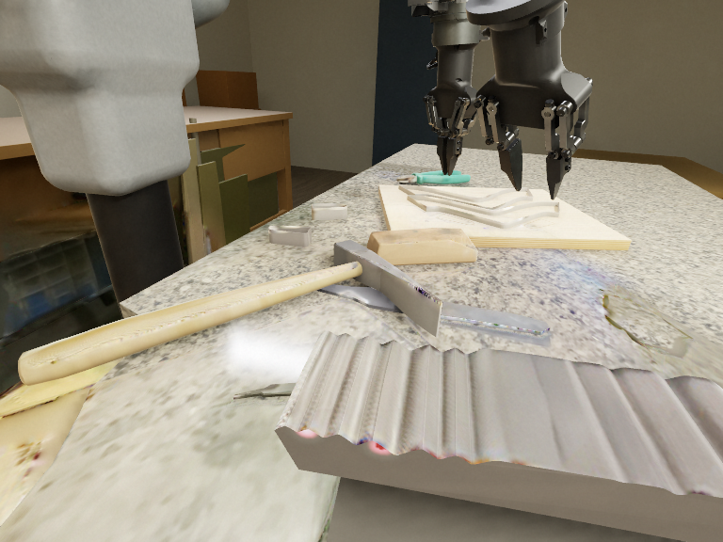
[request] How far would I have to move to get from the bent metal strip seen at x=412, y=187 to the brown block seen at x=422, y=241 in a straight line?
[reply] 29.7 centimeters
[request] Need depth of the brown block seen at x=422, y=241 from the camera.
[reply] 45.0 centimeters
[request] How far does the bent metal strip seen at x=412, y=187 lie from the point of view of this shot?
[reply] 71.9 centimeters
